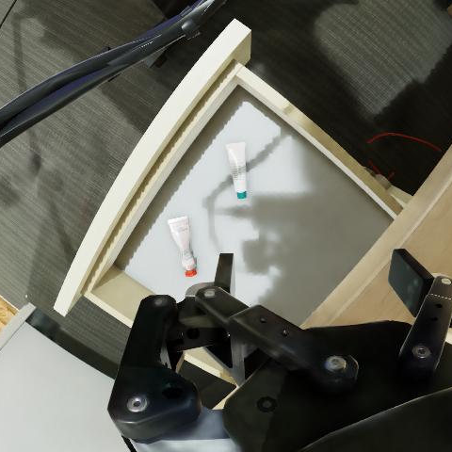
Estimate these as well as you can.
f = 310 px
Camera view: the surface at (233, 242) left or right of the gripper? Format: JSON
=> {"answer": "left"}
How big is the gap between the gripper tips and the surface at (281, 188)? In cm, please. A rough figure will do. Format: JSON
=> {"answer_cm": 22}
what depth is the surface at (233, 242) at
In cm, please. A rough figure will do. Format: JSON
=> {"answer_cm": 41}
